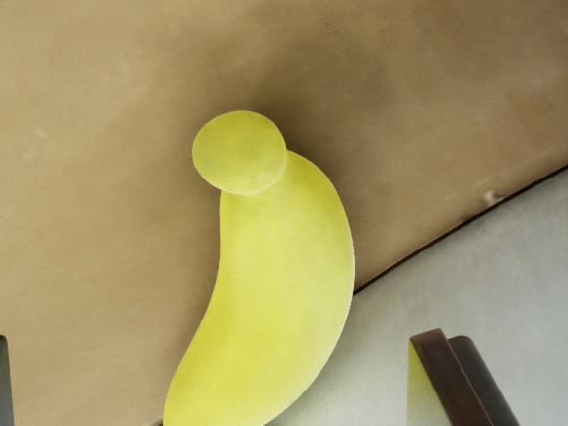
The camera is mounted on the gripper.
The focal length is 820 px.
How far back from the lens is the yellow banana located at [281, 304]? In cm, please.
17.0 centimetres

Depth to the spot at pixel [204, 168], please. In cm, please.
14.3 centimetres

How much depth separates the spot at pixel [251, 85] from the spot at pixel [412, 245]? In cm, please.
3.7 centimetres

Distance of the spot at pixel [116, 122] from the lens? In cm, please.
17.3 centimetres

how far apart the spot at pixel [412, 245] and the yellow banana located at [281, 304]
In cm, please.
5.1 centimetres

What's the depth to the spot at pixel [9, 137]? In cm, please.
17.3 centimetres

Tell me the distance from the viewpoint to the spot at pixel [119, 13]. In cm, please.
15.7 centimetres

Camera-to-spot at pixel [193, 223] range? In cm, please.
19.4 centimetres

